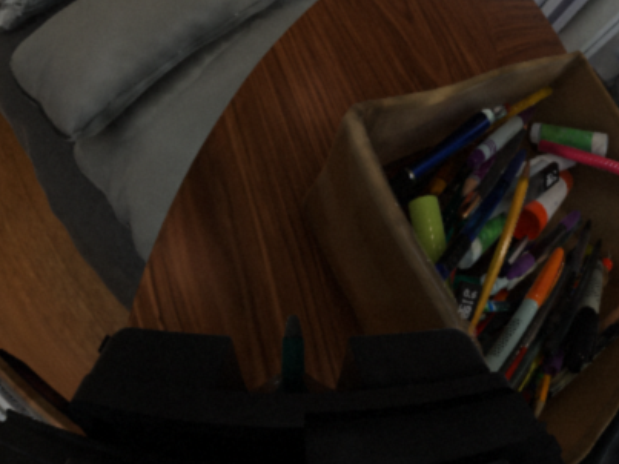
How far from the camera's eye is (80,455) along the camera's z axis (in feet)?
0.102

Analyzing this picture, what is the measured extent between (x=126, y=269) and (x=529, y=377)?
0.745m

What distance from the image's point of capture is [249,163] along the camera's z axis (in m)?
0.224

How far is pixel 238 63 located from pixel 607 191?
63.4 cm

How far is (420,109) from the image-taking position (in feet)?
0.467

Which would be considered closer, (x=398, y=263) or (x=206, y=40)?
(x=398, y=263)

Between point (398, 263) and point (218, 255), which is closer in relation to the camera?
point (398, 263)

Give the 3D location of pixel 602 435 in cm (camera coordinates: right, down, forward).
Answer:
(112.2, 82.9, 81.4)

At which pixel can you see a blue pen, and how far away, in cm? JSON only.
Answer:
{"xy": [483, 215], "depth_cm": 17.7}

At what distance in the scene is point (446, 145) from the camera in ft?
0.617

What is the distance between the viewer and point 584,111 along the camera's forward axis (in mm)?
203

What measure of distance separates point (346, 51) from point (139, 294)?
246mm

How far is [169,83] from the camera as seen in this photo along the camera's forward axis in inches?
22.94

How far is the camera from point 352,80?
254 mm

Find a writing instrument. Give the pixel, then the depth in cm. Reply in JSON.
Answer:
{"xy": [539, 314], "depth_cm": 18.2}

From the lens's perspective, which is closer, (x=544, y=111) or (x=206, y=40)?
(x=544, y=111)

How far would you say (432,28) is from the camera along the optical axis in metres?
0.289

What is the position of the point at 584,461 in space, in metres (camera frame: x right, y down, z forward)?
(1.035, 0.914, 0.799)

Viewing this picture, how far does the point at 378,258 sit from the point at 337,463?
0.108 metres
